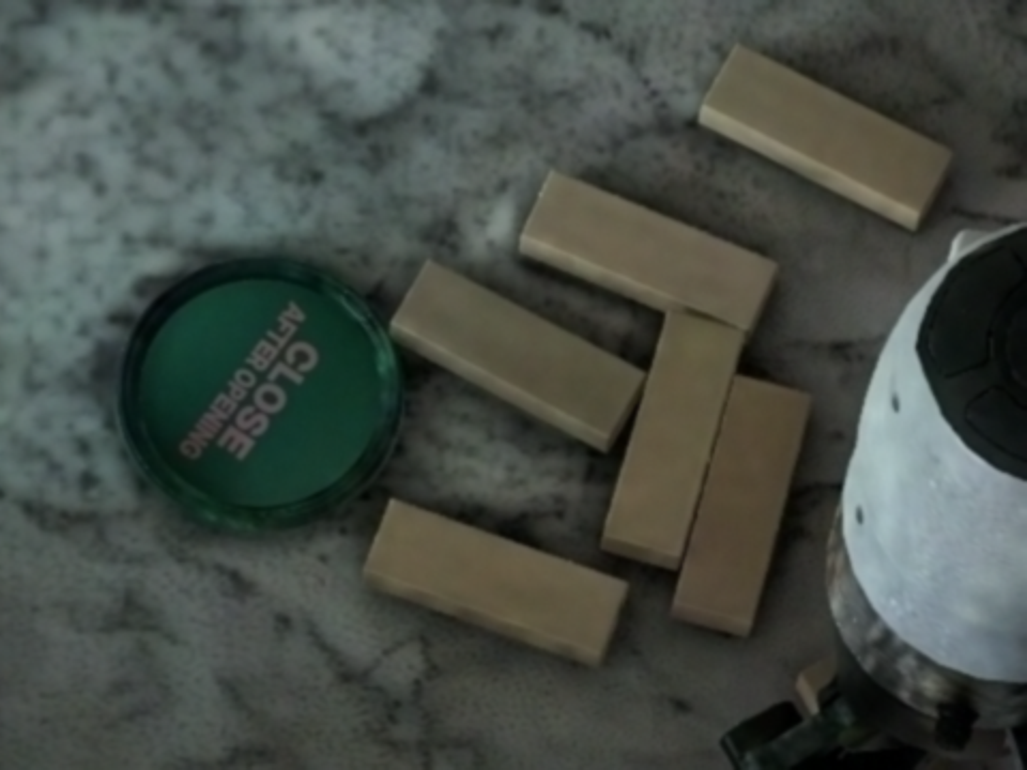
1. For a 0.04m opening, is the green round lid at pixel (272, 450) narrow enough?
No.
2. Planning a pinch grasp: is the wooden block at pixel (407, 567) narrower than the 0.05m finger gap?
Yes.
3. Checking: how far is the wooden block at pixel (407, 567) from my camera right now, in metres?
That's 1.6m.
